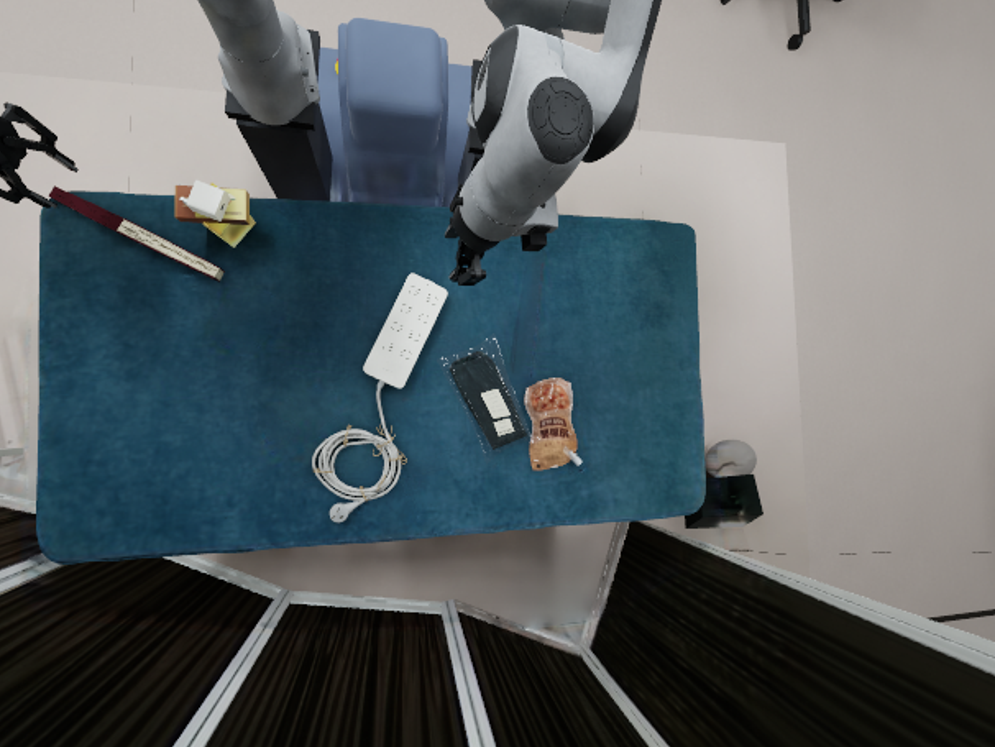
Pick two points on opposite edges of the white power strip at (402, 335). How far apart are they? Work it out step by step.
Physical size ≈ 25.3 cm
Endpoints: (377, 388), (430, 280)
Size in pixels = √((430 - 377)² + (388 - 280)²) = 120 px
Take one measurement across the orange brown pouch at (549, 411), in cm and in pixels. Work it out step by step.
Physical size ≈ 20.0 cm
Endpoints: (546, 379), (555, 467)
Size in pixels = √((555 - 546)² + (467 - 379)²) = 88 px
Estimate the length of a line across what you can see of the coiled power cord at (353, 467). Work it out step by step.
Physical size ≈ 16.0 cm
Endpoints: (325, 486), (392, 443)
Size in pixels = √((392 - 325)² + (486 - 443)²) = 80 px
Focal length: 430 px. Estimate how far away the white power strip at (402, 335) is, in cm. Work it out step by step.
Distance from the camera = focal length · physical size / size in pixels = 430 · 25.3 / 120 = 90.7 cm
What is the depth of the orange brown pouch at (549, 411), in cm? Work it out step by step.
Distance from the camera = focal length · physical size / size in pixels = 430 · 20.0 / 88 = 97.7 cm
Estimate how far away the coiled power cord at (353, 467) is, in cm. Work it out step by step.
Distance from the camera = focal length · physical size / size in pixels = 430 · 16.0 / 80 = 86.0 cm
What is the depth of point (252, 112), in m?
0.87
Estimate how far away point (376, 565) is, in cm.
154.0
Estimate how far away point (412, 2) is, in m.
1.65
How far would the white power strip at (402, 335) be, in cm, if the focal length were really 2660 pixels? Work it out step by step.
Distance from the camera = focal length · physical size / size in pixels = 2660 · 25.3 / 120 = 560.8 cm
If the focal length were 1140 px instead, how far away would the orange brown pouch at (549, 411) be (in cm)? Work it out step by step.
Distance from the camera = focal length · physical size / size in pixels = 1140 · 20.0 / 88 = 259.1 cm
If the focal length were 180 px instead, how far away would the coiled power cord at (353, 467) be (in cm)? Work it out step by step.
Distance from the camera = focal length · physical size / size in pixels = 180 · 16.0 / 80 = 36.0 cm
